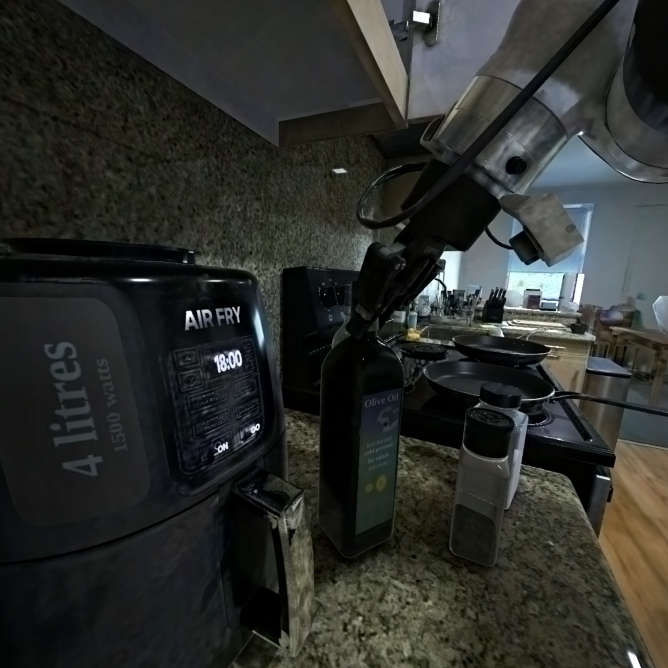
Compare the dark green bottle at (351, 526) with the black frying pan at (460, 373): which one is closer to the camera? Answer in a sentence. Of the two, the dark green bottle at (351, 526) and the black frying pan at (460, 373), the one nearest the camera is the dark green bottle.
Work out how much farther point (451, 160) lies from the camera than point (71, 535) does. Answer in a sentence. The depth of point (451, 160) exceeds that of point (71, 535) by 0.075 m.
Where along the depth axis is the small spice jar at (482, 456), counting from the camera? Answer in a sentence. The depth at the small spice jar at (482, 456) is 0.333 m.
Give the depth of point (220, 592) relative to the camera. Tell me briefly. Point (220, 592) lies at roughly 0.224 m from the camera.
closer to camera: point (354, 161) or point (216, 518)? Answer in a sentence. For point (354, 161) versus point (216, 518), closer to the camera is point (216, 518).
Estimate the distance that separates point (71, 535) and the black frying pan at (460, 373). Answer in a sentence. The real-world distance between point (71, 535) and the black frying pan at (460, 373) is approximately 0.818 m.
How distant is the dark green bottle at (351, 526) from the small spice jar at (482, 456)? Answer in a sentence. The Euclidean distance from the small spice jar at (482, 456) to the dark green bottle at (351, 526) measures 0.161 m.
